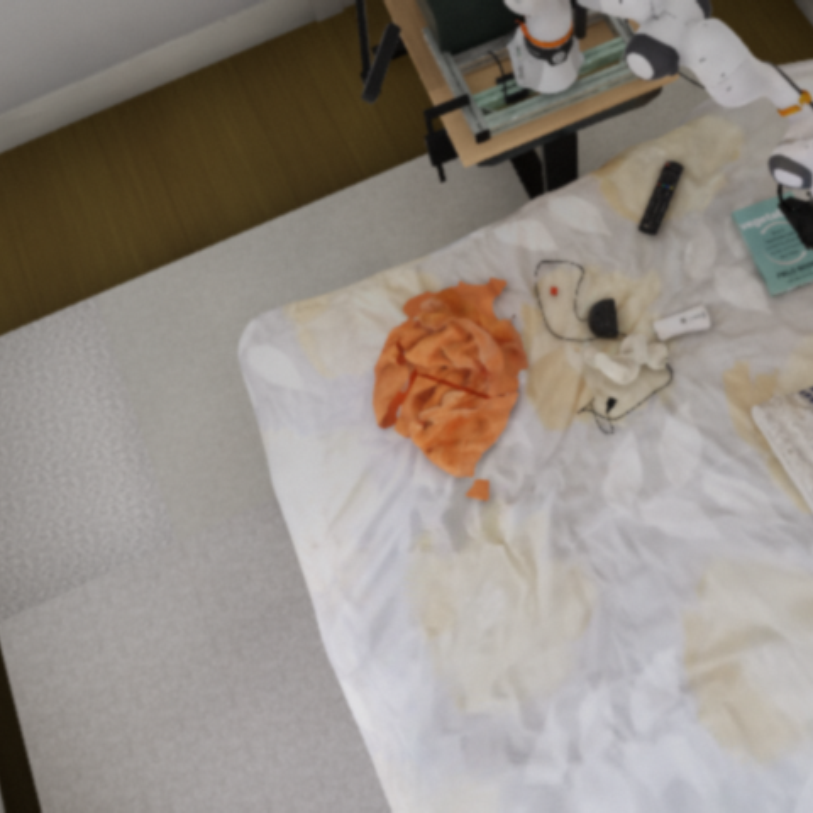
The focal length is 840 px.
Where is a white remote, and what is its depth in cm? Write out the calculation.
Pixel: (671, 326)
Opposite edges: (657, 334), (709, 315)
Size in pixels = √((709 − 657)² + (334 − 315)²) = 55 px
Physical size ≈ 13.3 cm
Distance from the camera = focal length × physical size / size in pixels = 840 × 13.3 / 55 = 203.1 cm
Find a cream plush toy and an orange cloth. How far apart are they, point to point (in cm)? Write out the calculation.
Cream plush toy: pixel (642, 349), depth ≈ 193.3 cm
Orange cloth: pixel (447, 354), depth ≈ 187.4 cm
Offset in the image plane ≈ 44.6 cm
Depth offset = 193.3 − 187.4 = 5.9 cm
Straight-line distance = √(offset in the image plane² + depth offset²) = √(44.6² + 5.9²) = 45.0 cm
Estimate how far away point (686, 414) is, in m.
1.96
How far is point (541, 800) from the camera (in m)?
1.68
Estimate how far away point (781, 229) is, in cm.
206.1
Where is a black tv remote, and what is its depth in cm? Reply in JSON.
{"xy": [661, 197], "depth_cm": 211.8}
